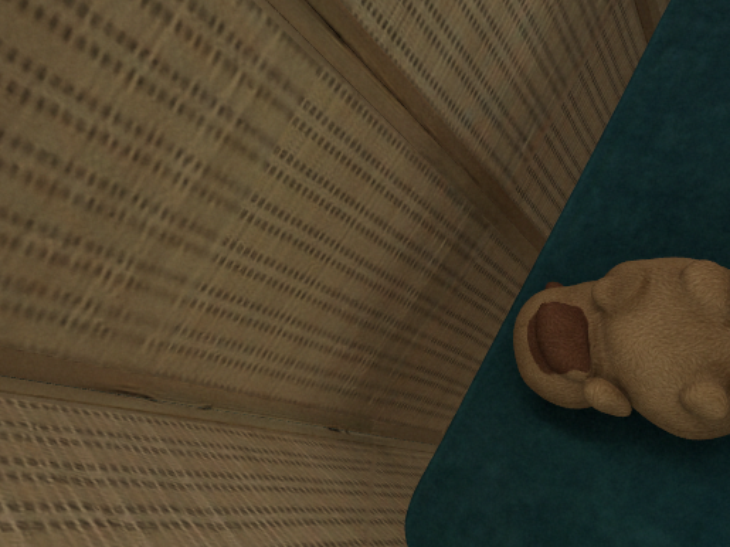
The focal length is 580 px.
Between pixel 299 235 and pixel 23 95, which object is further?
pixel 299 235

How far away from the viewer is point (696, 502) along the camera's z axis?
0.48 m

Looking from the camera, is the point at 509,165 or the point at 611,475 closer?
the point at 611,475

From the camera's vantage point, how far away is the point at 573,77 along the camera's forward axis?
3.389ft

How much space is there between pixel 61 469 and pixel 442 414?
35.10 inches

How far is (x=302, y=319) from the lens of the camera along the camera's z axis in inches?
34.48

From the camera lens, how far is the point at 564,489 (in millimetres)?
541

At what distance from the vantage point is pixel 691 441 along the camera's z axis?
492mm

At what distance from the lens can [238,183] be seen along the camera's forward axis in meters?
0.70

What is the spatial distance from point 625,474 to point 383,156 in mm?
506

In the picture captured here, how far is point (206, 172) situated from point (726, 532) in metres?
0.61

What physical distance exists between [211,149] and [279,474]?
43.0 cm

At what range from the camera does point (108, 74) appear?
556mm

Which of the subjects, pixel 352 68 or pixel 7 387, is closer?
pixel 7 387

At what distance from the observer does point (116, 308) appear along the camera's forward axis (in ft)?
2.23

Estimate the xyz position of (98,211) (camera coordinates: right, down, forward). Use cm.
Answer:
(-26.8, -6.3, 61.3)

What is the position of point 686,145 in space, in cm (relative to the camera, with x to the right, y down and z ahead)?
(33.0, -13.2, 57.0)

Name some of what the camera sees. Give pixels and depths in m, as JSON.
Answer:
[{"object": "brown plush toy", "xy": [700, 380], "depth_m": 0.405}]
